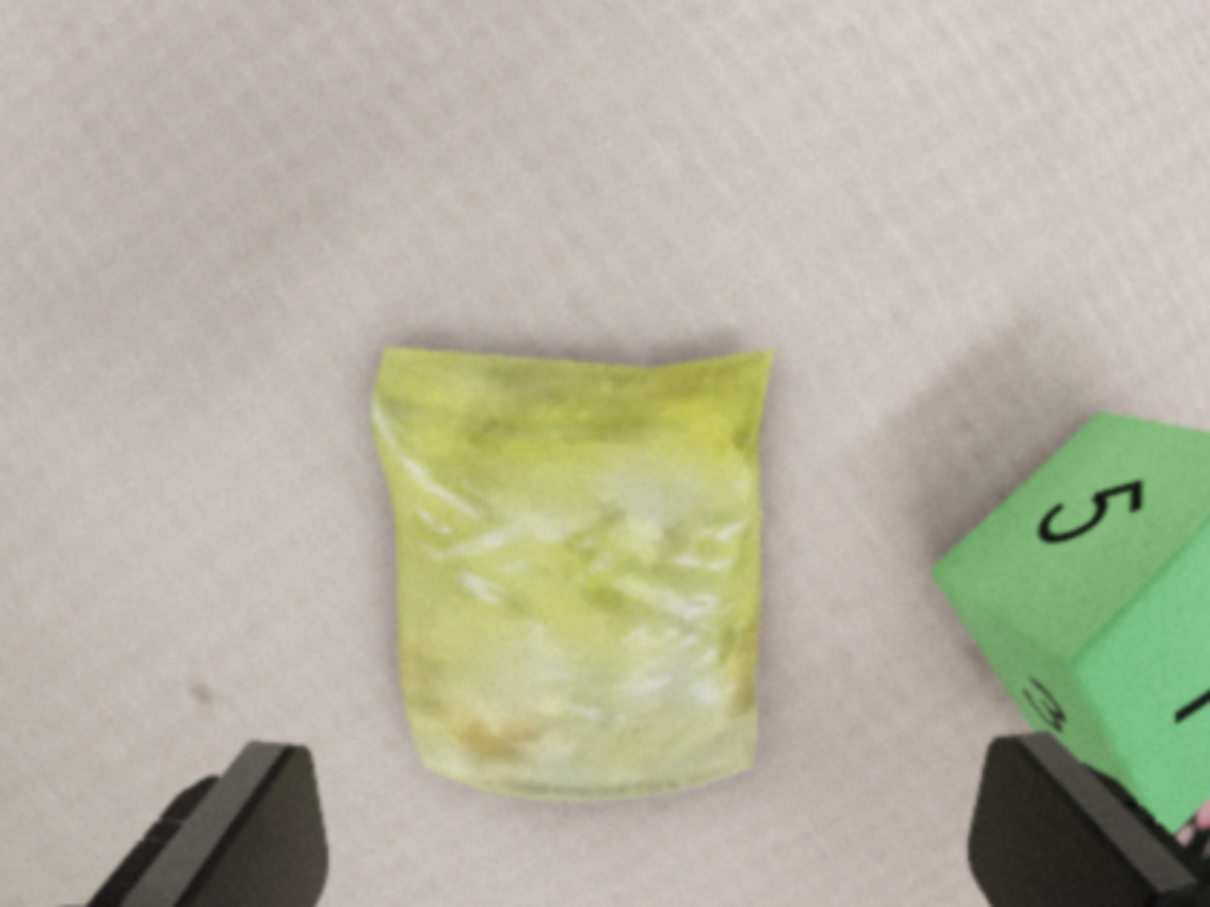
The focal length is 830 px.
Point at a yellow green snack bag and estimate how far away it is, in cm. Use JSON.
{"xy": [638, 511], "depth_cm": 17.7}
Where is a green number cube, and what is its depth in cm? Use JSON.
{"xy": [1148, 525], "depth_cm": 14.9}
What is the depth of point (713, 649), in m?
0.182
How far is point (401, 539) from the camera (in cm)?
18.2
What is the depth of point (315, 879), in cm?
9.0
